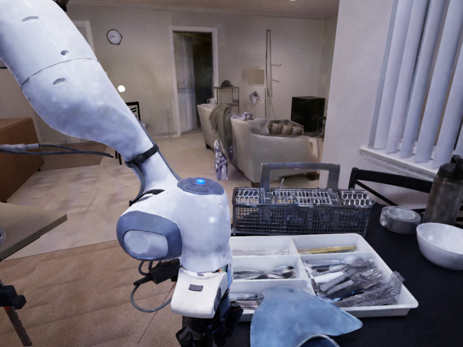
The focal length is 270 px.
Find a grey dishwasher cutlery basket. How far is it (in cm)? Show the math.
Position in the image: (263, 199)
Edge pixels: (232, 197), (371, 201)
Size in the image = √((371 - 232)² + (201 - 197)²) = 139 px
Physical size ≈ 46.7 cm
Depth = focal length × physical size / size in the image = 270 × 46.7 / 139 = 90.7 cm
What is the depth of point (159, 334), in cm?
136.7
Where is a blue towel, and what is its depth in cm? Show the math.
Position in the image: (279, 323)
Edge pixels: (252, 316), (354, 316)
Size in the image = 354 - 252 = 102 px
Physical size ≈ 21.5 cm
Depth = focal length × physical size / size in the image = 270 × 21.5 / 102 = 56.9 cm
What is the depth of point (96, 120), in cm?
38.0
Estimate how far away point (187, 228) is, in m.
0.39
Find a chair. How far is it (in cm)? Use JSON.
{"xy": [375, 176], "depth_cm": 119.0}
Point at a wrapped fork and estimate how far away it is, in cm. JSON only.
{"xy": [374, 296], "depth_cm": 62.0}
